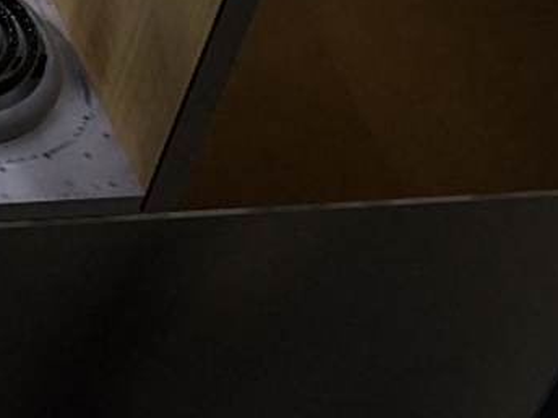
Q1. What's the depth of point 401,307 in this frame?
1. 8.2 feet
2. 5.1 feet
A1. 2

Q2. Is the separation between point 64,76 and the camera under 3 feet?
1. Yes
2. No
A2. 2

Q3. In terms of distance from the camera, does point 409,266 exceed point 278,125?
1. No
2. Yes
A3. 1

